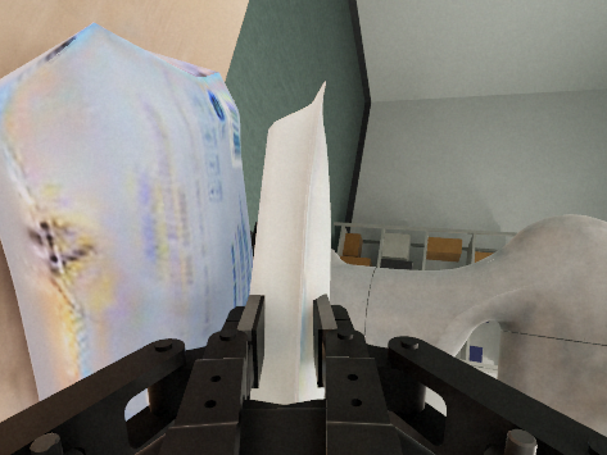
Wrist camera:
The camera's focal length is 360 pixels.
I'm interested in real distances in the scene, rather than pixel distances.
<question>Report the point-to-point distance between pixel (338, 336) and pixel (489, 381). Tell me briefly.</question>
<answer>Roughly 4.2 centimetres in a straight line.</answer>
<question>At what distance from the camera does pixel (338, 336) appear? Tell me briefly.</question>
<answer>Roughly 11.0 centimetres.</answer>
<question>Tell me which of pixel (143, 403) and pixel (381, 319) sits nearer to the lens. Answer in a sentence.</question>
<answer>That's pixel (143, 403).</answer>
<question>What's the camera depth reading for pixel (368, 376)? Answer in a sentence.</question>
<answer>I'd estimate 8.1 centimetres.</answer>
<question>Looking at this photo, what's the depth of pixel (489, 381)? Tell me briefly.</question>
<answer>Estimated at 8.8 centimetres.</answer>
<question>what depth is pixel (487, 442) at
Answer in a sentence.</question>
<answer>The depth is 7.8 centimetres.</answer>
